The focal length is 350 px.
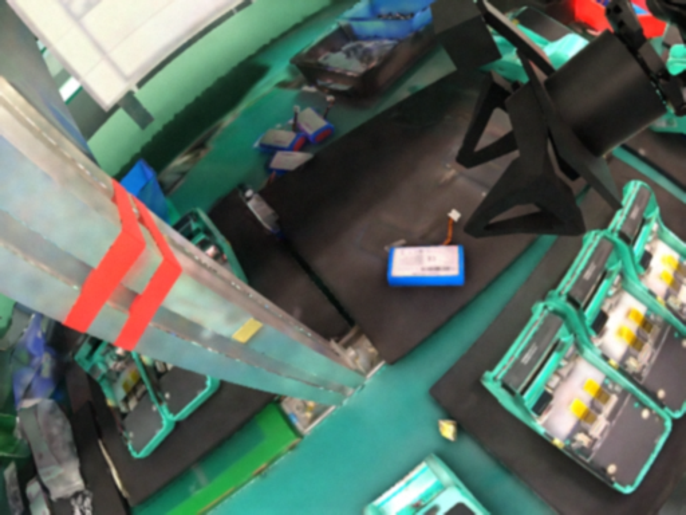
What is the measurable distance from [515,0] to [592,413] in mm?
614

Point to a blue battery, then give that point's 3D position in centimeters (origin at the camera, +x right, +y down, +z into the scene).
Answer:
[437, 267], at (8.1, 0.9, 29.2)

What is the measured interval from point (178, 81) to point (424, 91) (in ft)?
2.304

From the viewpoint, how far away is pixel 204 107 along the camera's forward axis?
63.5cm

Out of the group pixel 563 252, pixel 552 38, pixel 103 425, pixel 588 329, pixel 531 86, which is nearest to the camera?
pixel 531 86

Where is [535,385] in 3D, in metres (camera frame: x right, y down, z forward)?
(0.140, 0.093, 0.214)

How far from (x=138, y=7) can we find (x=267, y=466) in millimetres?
354

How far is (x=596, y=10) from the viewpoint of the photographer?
0.359 metres

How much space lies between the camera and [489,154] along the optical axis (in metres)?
0.244

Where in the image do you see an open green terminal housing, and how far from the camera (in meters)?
[127,380], 0.353 meters

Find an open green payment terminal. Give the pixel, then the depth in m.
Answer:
[626,311], 0.233 m

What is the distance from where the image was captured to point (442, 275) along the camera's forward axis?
0.288 meters

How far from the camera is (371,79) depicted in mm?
447

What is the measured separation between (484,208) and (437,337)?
146 mm

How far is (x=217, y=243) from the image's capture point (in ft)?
1.221

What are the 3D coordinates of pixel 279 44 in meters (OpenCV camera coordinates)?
(-0.143, -0.476, 0.669)

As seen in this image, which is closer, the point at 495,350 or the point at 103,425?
the point at 495,350

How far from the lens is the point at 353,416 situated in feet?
0.956

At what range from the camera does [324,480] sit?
27.0 cm

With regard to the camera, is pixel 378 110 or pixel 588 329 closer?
pixel 588 329

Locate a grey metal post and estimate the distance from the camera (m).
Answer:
(60, 239), 0.072 m
